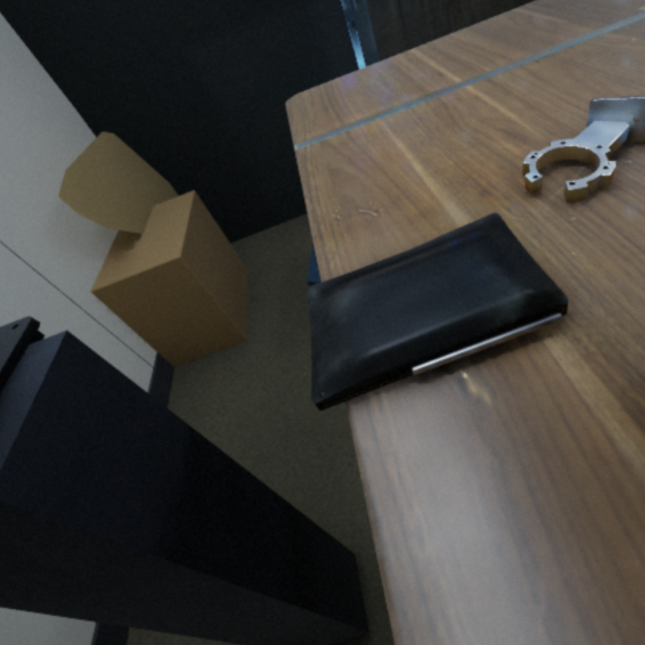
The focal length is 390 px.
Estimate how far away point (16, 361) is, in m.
0.33
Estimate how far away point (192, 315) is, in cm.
138.6
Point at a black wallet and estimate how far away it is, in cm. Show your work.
Pixel: (415, 313)
Endpoints: (311, 348), (537, 263)
Apparent size = √((537 - 311)² + (348 - 263)²) = 241 px
Physical size ≈ 13.8 cm
Distance = focal length × physical size / apparent size = 390 × 13.8 / 241 = 22.3 cm
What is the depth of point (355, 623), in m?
0.76
